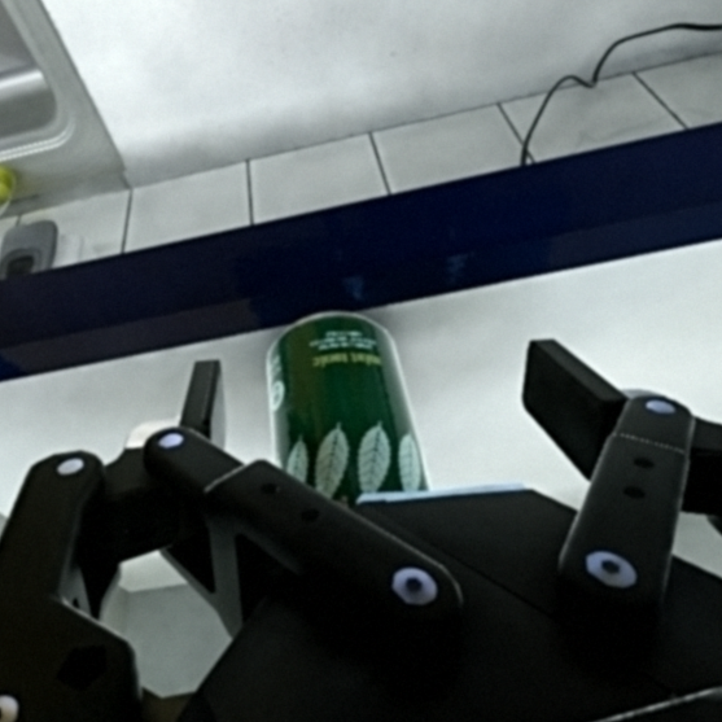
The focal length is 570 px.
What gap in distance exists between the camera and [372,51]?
783 mm

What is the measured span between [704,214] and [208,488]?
0.803 feet

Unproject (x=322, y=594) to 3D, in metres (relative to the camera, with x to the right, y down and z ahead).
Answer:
(-0.007, 0.032, 0.082)

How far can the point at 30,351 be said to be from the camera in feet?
0.811

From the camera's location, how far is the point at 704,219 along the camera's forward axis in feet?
0.830

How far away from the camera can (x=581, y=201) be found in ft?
0.878

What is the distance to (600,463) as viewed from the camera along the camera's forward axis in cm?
10.2

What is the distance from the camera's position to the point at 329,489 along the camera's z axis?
191mm

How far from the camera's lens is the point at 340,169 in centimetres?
84.2

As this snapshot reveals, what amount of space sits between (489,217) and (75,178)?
81.4 centimetres

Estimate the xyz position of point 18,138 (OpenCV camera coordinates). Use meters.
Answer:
(-0.535, -0.348, 0.773)

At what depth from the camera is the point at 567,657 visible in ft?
0.246

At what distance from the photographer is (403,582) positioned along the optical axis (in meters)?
0.075

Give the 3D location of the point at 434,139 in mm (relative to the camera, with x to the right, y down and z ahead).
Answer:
(97, -345, 859)
